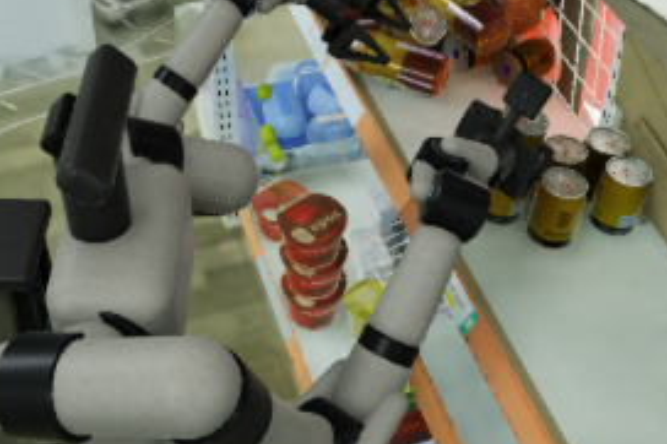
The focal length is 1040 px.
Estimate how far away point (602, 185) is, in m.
1.401
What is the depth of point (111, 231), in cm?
95.2
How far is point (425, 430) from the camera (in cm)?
205.2
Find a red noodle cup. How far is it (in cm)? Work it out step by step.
Position in the image: (307, 285)
Edge pixels: (284, 271), (343, 269)
Size in pixels = sqrt((343 - 284)^2 + (271 - 269)^2) = 59 px
True size: about 12.2 cm
Depth = focal length * true size / size in pixels = 1040 * 12.2 / 59 = 215.1 cm
